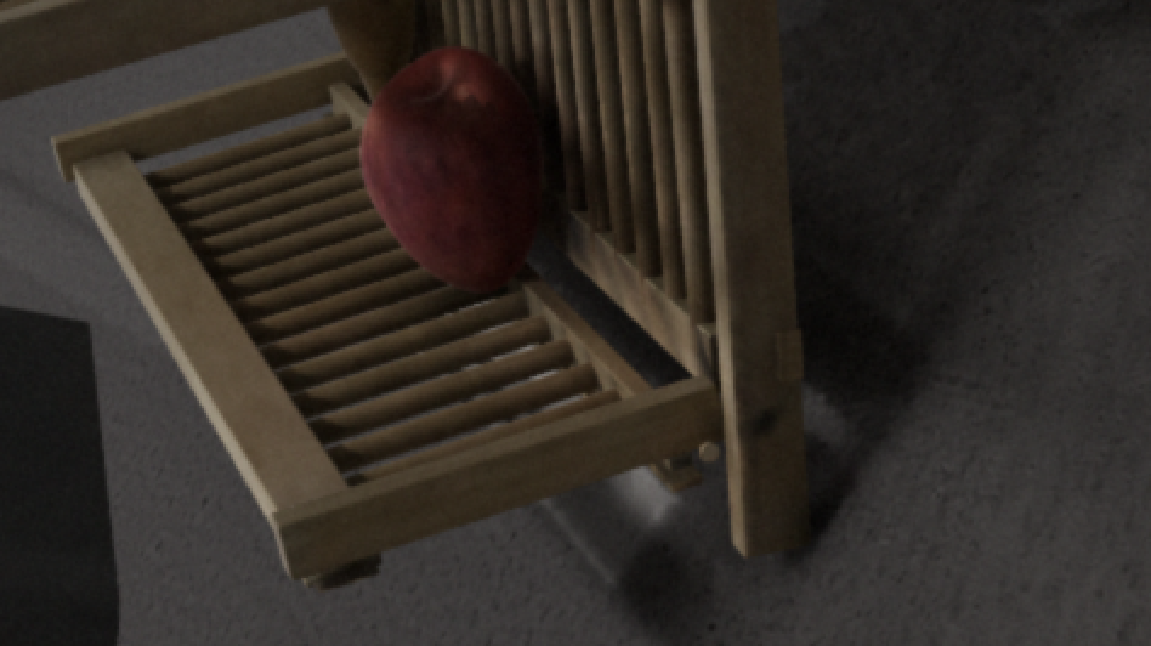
What's the minimum gripper opening that fits around the apple?
A: 0.06 meters
B: 0.22 meters
C: 0.03 meters
D: 0.11 meters
Answer: A
